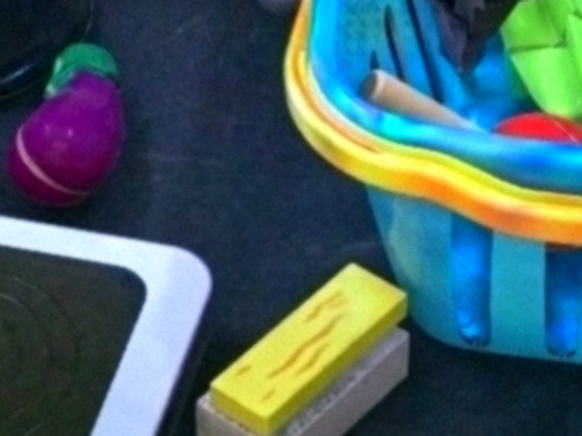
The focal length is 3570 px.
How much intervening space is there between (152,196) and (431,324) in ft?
0.424

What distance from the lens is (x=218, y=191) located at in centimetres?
130.3

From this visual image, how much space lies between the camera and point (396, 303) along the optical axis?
121.3 centimetres

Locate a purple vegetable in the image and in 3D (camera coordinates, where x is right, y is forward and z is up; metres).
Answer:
(73, 127), at (-0.077, 1.272, 0.032)

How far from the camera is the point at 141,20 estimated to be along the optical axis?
137.3cm

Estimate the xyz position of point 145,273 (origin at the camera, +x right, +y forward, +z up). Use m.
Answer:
(-0.050, 1.224, -0.019)

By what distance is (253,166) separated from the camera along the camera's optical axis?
4.307 ft

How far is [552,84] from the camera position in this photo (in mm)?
1301

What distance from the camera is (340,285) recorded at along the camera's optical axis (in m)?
1.219

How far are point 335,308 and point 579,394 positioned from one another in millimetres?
91

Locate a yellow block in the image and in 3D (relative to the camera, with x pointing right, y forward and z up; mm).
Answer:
(285,381), at (-2, 1186, -54)

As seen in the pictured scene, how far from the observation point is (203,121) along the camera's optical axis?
4.365ft

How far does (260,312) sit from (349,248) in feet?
0.149

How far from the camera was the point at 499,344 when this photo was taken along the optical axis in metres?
1.228

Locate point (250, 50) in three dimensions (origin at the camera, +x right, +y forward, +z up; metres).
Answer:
(-0.016, 1.360, 0.064)

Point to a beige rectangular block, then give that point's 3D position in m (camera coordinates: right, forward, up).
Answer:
[317, 429], at (0.009, 1.195, -0.071)
